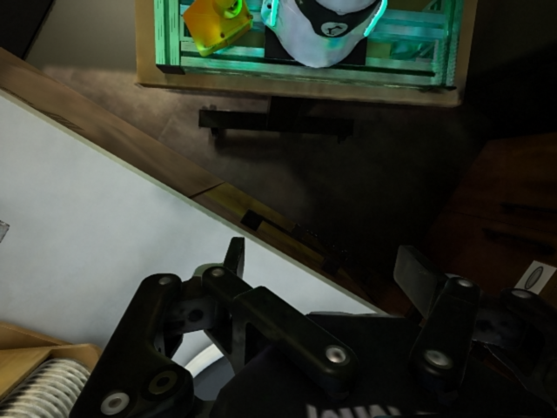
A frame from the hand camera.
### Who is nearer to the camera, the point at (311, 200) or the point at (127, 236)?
the point at (127, 236)

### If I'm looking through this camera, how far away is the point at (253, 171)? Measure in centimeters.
127.4 cm

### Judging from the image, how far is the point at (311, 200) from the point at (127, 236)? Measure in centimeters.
97.4 cm

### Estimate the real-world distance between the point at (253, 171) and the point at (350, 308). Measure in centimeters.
90.2 cm

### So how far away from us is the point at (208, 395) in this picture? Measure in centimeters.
43.9 cm

